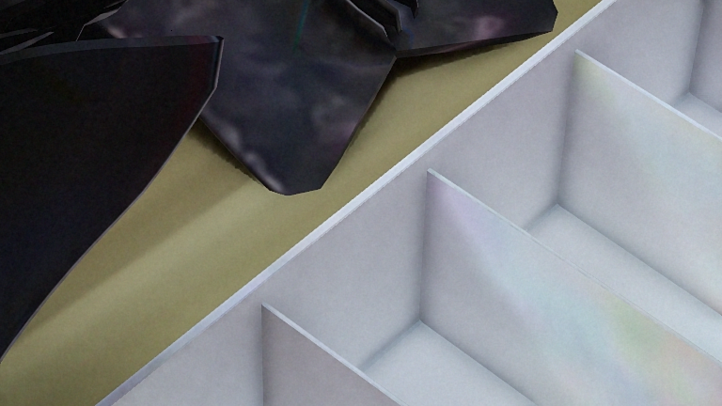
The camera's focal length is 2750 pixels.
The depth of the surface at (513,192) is 76.3 centimeters.
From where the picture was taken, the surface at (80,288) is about 77.0 centimeters away.
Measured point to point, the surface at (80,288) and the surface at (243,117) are 7.2 centimeters apart.
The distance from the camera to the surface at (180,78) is 53.3 centimeters.
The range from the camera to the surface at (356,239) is 70.3 centimeters.
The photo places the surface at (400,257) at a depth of 73.0 centimeters.
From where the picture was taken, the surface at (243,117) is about 79.8 centimeters away.
